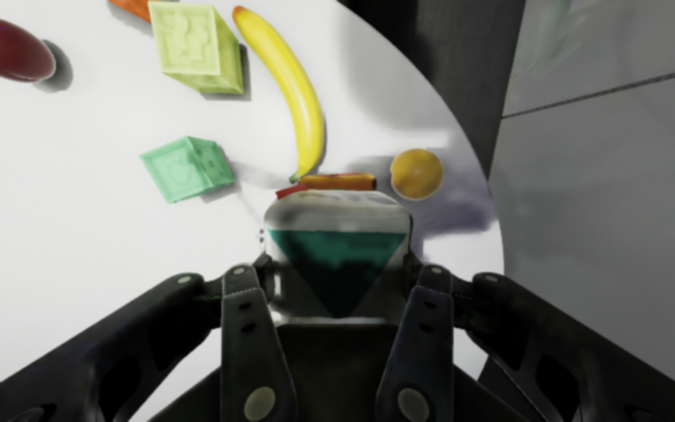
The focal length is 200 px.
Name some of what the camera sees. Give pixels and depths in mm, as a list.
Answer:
- light green cube (192, 57): 179 mm
- yellow orange fruit (416, 183): 215 mm
- yellow banana (288, 68): 199 mm

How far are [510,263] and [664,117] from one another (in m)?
0.614

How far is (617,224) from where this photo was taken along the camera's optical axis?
559mm

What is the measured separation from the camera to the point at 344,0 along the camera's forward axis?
2.669 feet

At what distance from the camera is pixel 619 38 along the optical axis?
1.832 ft

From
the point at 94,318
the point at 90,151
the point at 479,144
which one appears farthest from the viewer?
the point at 479,144

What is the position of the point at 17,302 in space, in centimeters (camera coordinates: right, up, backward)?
(-47.2, -13.5, -29.0)

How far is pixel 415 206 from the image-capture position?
0.276m

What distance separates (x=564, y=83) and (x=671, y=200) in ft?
1.555

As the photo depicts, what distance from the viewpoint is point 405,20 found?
2.748 ft

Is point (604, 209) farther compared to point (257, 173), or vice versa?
point (604, 209)

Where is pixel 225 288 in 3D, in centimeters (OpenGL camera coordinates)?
(-4.1, -2.8, -7.1)

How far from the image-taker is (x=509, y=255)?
2.918 ft

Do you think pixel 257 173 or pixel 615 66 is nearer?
pixel 257 173

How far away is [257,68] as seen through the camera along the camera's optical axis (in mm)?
228

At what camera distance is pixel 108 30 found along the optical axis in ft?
0.700

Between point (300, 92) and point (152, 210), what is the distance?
0.250 metres

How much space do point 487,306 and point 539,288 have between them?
3.410ft
